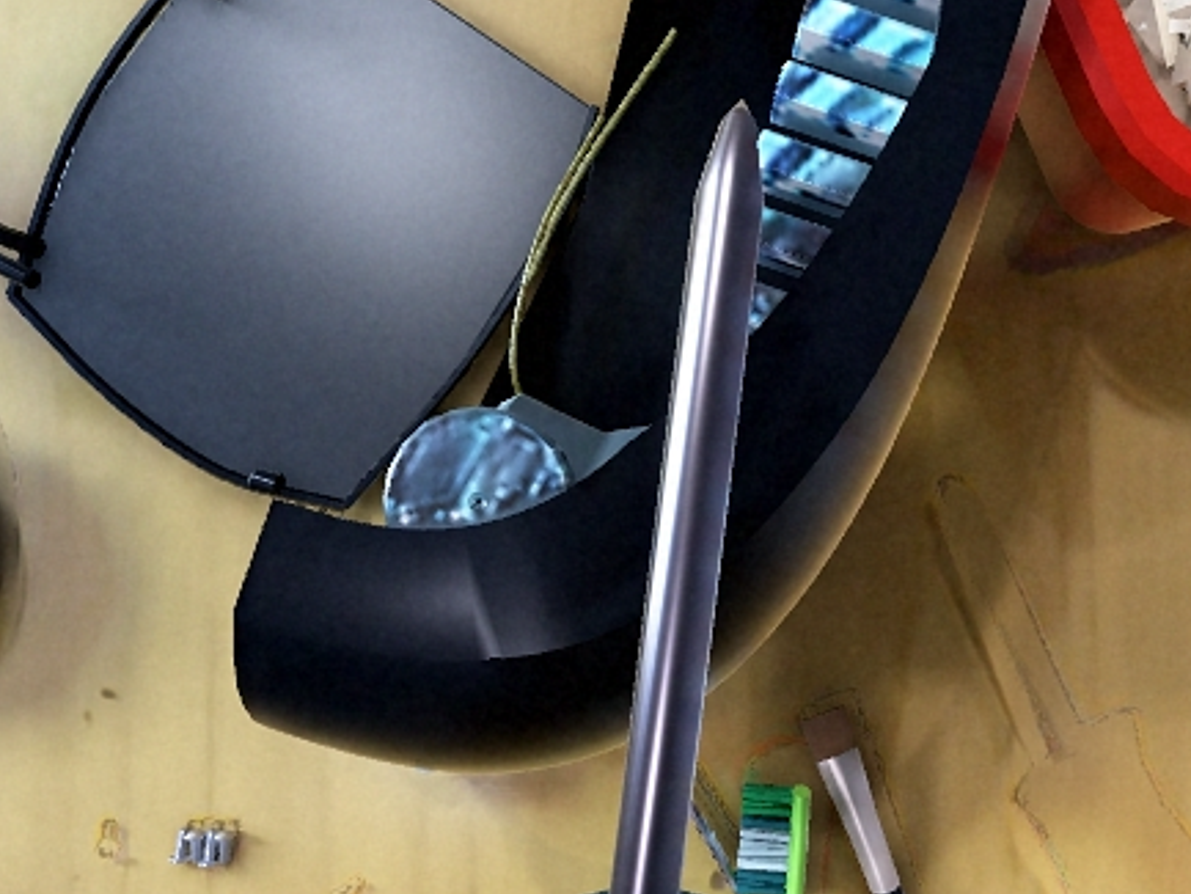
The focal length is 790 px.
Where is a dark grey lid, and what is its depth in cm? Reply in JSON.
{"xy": [292, 314], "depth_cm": 23.7}
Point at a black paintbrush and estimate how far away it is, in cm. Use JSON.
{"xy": [881, 876], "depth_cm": 23.3}
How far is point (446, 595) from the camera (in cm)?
12.0
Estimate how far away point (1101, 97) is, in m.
0.179
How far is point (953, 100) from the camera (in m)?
0.128
